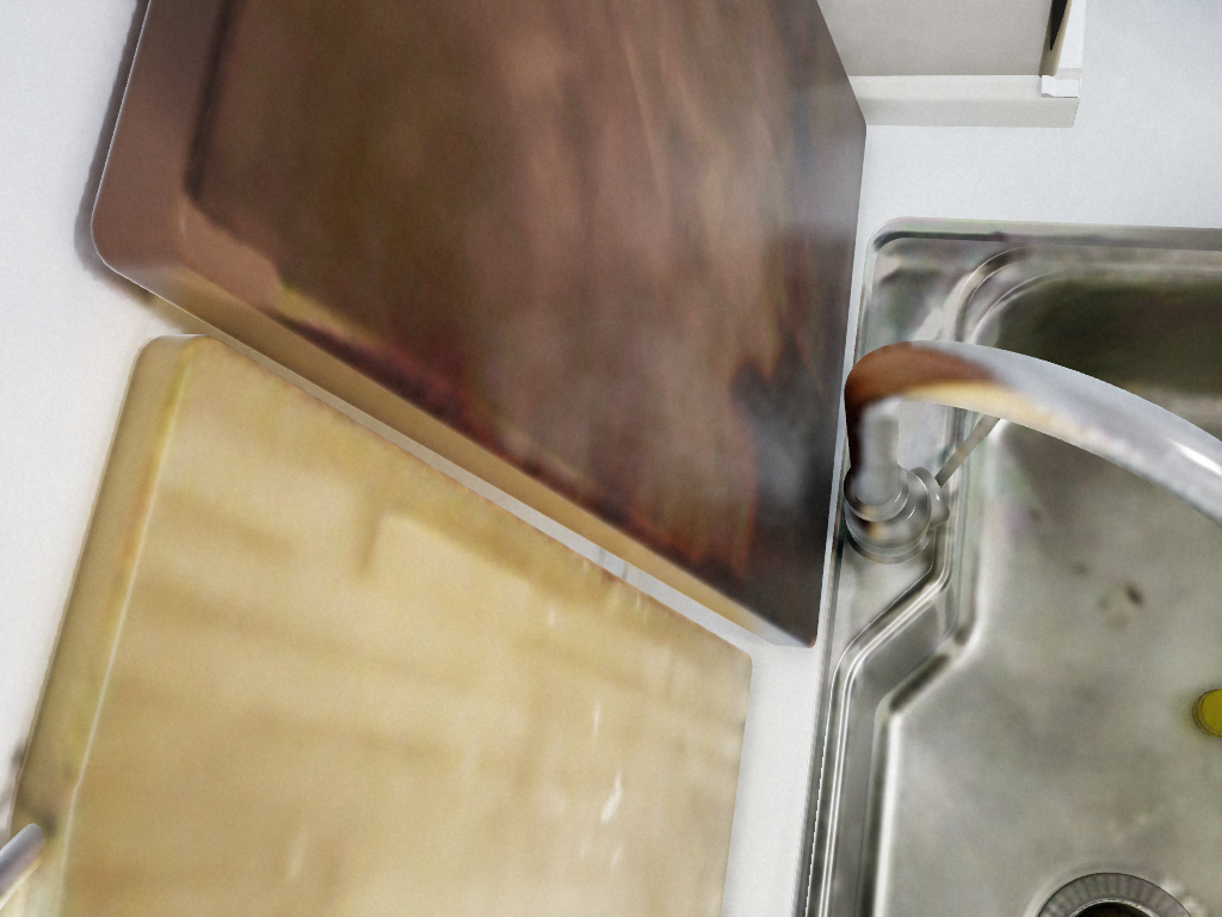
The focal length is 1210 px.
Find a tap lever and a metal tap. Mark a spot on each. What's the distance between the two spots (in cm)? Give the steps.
Tap lever: at (967, 448), depth ≈ 64.8 cm
Metal tap: at (912, 530), depth ≈ 64.7 cm
Gap across the image ≈ 5.3 cm
Depth gap = 64.8 − 64.7 = 0.1 cm
Straight-line distance = √(gap across the image² + depth gap²) = √(5.3² + 0.1²) = 5.3 cm
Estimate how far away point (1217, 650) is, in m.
0.802
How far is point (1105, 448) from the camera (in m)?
0.390
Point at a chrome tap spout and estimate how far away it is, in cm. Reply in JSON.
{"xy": [992, 379], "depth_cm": 40.5}
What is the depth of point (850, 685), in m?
0.683
